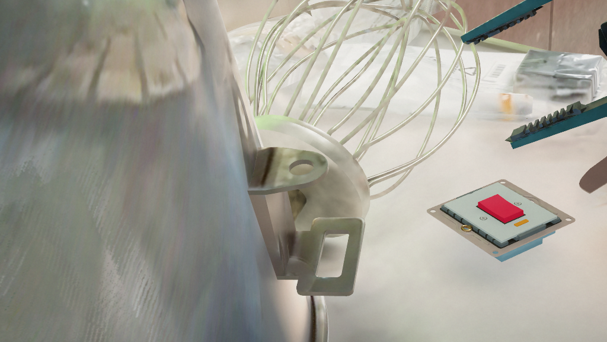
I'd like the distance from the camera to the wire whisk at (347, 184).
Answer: Around 646 mm.
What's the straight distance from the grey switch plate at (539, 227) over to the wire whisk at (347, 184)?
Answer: roughly 152 mm
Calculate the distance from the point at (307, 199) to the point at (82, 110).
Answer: Roughly 358 mm in a straight line.
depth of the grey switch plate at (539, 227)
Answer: That's 660 mm.
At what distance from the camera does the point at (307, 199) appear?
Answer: It's roughly 683 mm from the lens.
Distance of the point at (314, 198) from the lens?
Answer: I'd estimate 677 mm.
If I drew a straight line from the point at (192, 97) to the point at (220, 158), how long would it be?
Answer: 39 mm or so.
